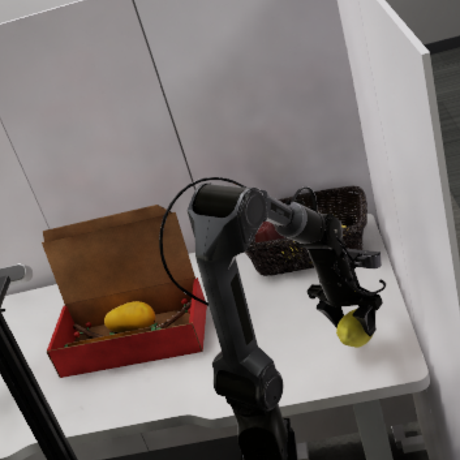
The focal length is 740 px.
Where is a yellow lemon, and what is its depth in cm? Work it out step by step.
Pixel: (352, 332)
Edge pixels: (342, 318), (362, 345)
Apparent span = sqrt((362 - 342)^2 + (345 - 318)^2) = 34 px
Real span ≈ 5.9 cm
Depth = focal length * real span / apparent span = 740 * 5.9 / 34 = 128.4 cm
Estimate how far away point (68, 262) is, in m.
1.623
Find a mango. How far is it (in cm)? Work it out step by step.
Pixel: (125, 318)
Edge pixels: (104, 321), (153, 311)
Apparent span = sqrt((153 - 104)^2 + (321 - 311)^2) = 50 px
Real span ≈ 11.4 cm
Depth = focal length * real span / apparent span = 740 * 11.4 / 50 = 168.7 cm
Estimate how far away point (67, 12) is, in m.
1.578
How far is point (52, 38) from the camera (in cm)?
161.1
